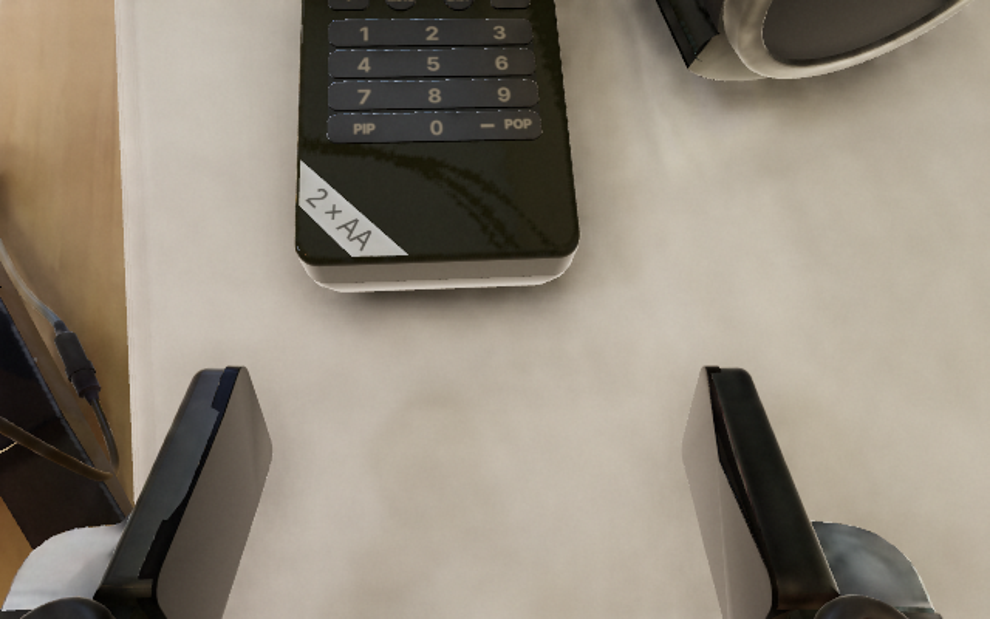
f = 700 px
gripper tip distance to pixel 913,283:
4.4 inches.
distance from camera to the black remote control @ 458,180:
5.3 inches.
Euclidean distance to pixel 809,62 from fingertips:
4.0 inches.
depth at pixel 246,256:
6.1 inches.
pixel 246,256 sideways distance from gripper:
Left by 2.0 inches.
